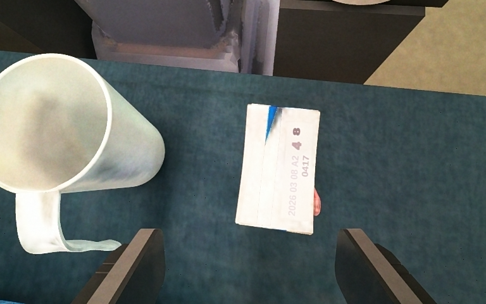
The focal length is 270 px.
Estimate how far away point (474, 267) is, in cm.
22.2
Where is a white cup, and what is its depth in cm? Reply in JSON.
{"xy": [101, 147], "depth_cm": 14.3}
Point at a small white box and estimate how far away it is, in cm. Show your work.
Position in the image: (278, 182)
Endpoints: (276, 229), (289, 107)
Apparent size = sqrt((289 - 276)^2 + (229 - 107)^2) = 123 px
Physical size: about 6.3 cm
Depth = focal length * physical size / apparent size = 270 * 6.3 / 123 = 13.8 cm
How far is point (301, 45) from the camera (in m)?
0.34
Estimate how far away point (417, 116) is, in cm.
24.5
